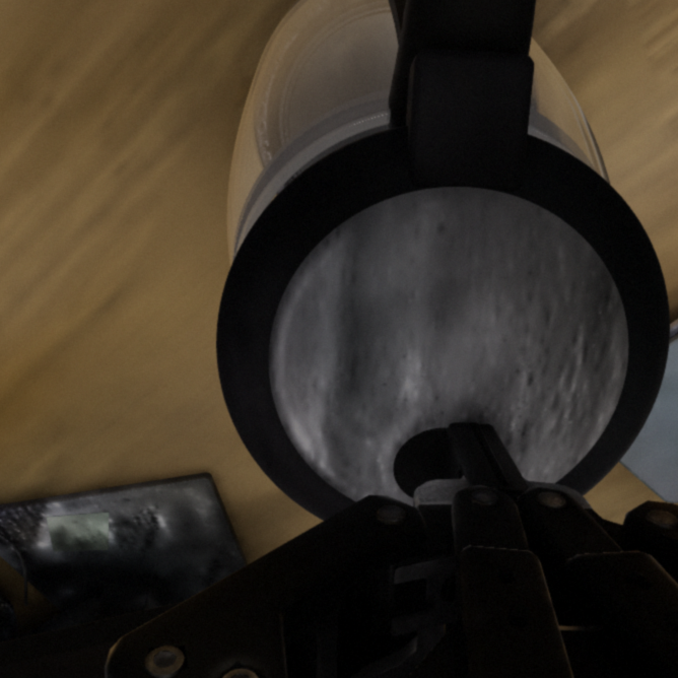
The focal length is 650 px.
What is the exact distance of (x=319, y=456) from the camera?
0.175m

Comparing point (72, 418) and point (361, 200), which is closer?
point (361, 200)

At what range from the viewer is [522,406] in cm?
16.4

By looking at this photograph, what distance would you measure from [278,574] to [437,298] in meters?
0.078

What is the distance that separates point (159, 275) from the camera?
1.483 ft

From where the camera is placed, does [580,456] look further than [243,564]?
No

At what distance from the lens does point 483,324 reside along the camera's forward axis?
156 mm

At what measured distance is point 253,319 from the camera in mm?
165

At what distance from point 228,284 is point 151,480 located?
44.4 cm

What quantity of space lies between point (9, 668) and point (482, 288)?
0.526m

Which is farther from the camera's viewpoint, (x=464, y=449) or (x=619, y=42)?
(x=619, y=42)

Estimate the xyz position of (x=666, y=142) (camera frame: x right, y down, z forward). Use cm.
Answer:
(19.7, -11.9, 39.4)

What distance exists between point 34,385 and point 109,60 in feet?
0.860

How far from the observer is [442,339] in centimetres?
15.7

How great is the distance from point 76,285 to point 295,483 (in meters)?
0.334

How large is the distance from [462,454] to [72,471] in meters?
0.497

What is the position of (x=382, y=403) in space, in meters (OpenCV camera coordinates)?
(0.011, 0.016, 0.163)

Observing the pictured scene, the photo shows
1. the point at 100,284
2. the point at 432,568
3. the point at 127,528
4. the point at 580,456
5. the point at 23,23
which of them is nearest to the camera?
the point at 432,568

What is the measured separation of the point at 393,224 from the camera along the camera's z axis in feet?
0.503

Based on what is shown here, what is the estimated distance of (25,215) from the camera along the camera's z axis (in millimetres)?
427

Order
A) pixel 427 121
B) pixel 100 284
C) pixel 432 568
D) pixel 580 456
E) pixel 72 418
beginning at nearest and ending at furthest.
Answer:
pixel 432 568 < pixel 427 121 < pixel 580 456 < pixel 100 284 < pixel 72 418

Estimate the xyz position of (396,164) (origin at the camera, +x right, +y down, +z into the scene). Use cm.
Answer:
(1.3, -4.1, 15.3)

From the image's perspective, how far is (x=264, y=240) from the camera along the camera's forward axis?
6.36 inches
